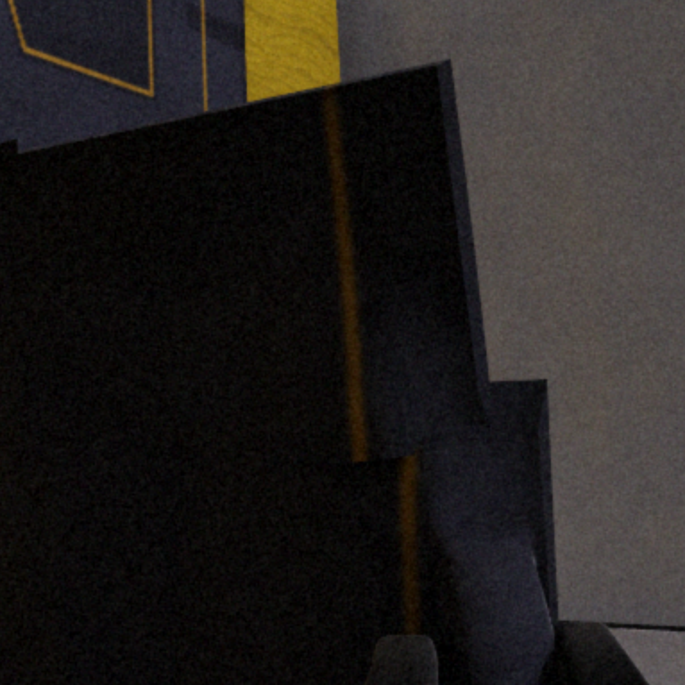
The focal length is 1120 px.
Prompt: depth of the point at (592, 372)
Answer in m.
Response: ~0.555 m

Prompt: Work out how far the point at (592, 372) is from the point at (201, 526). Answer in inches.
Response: ~16.8 in

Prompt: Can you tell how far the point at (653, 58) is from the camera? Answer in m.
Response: ~0.529 m

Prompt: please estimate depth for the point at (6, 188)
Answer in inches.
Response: ~6.9 in

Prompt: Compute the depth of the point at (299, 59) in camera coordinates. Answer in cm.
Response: ~53.3 cm

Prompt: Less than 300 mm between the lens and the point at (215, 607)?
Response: yes

